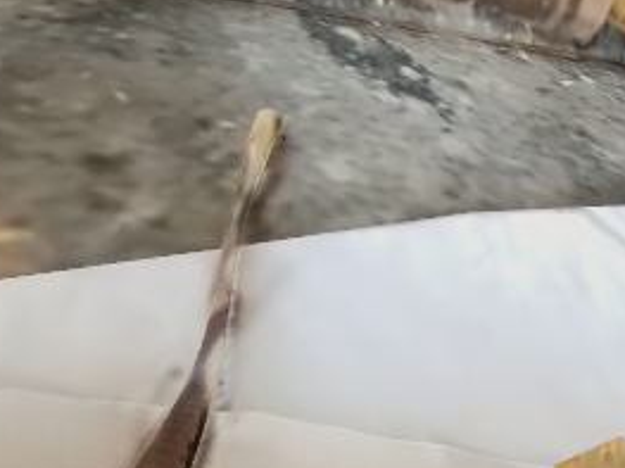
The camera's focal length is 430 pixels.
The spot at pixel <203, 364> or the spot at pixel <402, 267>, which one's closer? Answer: The nearer one is the spot at pixel <203, 364>.
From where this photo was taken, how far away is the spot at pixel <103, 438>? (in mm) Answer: Its depth is about 69 millimetres.
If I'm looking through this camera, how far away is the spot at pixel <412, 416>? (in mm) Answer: 98 millimetres from the camera.
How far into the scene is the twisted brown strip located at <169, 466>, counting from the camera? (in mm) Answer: Depth: 61 millimetres.
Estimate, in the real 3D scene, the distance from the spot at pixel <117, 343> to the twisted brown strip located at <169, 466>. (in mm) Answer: About 46 millimetres apart.
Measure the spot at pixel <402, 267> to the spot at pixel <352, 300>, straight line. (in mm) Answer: It's about 22 millimetres.
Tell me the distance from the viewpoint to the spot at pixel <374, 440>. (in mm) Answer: The camera is 79 millimetres from the spot at pixel <374, 440>.
